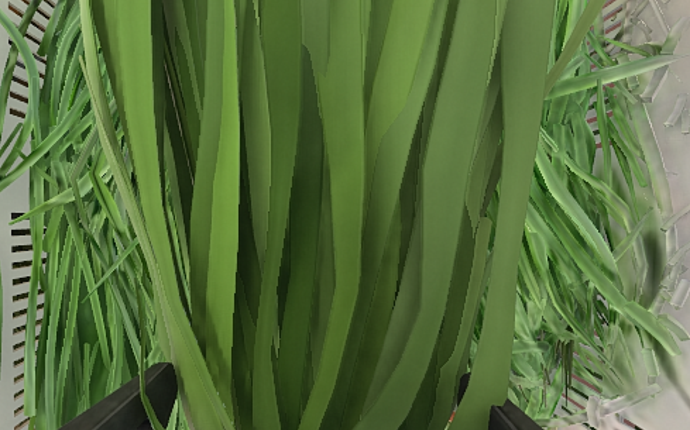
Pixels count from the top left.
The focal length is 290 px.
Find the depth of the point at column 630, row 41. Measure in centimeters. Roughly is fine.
23 centimeters
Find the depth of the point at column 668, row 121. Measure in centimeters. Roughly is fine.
20 centimeters
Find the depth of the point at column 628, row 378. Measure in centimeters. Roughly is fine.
22 centimeters
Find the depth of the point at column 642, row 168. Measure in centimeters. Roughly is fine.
22 centimeters
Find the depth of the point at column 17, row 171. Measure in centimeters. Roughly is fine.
15 centimeters
